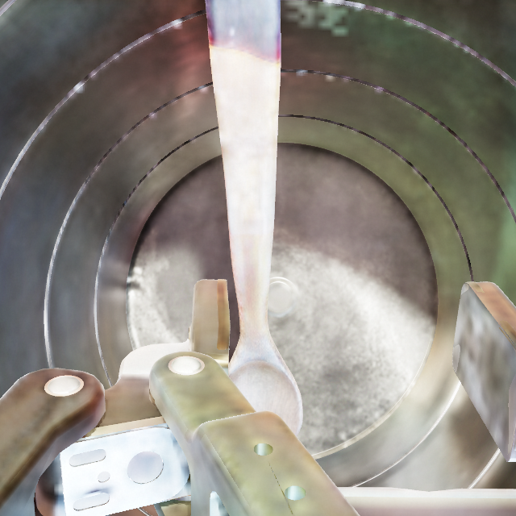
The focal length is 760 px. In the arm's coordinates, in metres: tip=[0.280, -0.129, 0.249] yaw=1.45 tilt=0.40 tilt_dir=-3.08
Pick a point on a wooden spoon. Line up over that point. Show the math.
Wooden spoon: at (251, 86)
Where the gripper would land: (299, 288)
Offset right in the picture: about -0.022 m
Offset up in the picture: about 0.068 m
Picture right, in the arm's axes = (cos(yaw), sin(yaw)) = (cos(1.45), sin(1.45)) = (0.121, 0.993)
Picture up, in the arm's axes = (-sin(yaw), cos(yaw)) = (-0.993, 0.121)
Move = offset right * picture right + offset up * picture up = -0.022 * (0.121, 0.993) + 0.068 * (-0.993, 0.121) = (-0.070, -0.014) m
Goal = tip + move = (0.280, -0.129) + (-0.070, -0.014) = (0.210, -0.143) m
Length of the move = sqrt((-0.070)^2 + (-0.014)^2) = 0.071 m
Lined up to begin with (within 0.02 m)? 0.071 >= 0.02, so no
